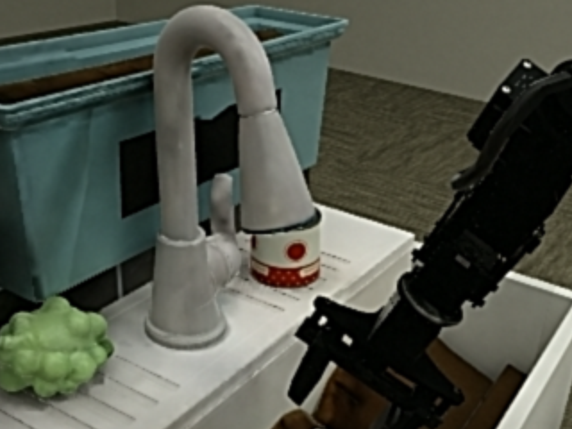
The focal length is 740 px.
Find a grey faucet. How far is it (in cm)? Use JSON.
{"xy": [192, 277], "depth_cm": 44.7}
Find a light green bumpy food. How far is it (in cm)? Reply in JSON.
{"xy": [56, 340], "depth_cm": 39.6}
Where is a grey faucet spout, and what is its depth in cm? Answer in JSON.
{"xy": [283, 192], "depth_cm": 37.1}
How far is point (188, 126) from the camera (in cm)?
40.9
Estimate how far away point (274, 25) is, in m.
0.592
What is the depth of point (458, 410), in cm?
60.0
